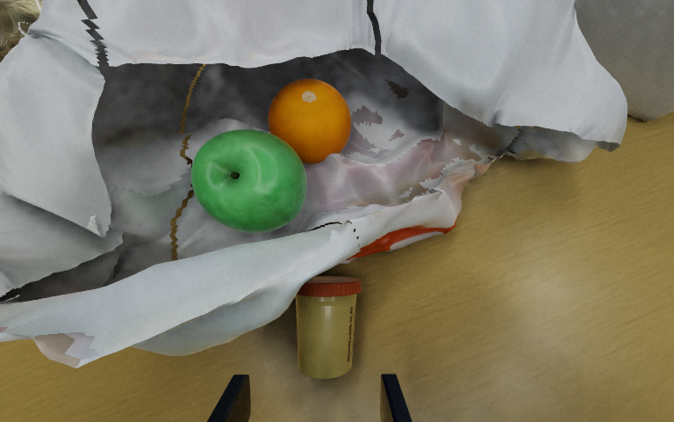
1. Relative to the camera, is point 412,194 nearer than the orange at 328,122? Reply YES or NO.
NO.
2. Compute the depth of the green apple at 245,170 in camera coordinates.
About 13.8cm.
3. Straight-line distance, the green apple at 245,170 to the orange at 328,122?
About 7.7cm.
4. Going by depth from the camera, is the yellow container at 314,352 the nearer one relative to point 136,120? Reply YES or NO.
YES.
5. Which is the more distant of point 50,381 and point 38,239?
Point 50,381.
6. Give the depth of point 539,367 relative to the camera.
About 16.2cm.
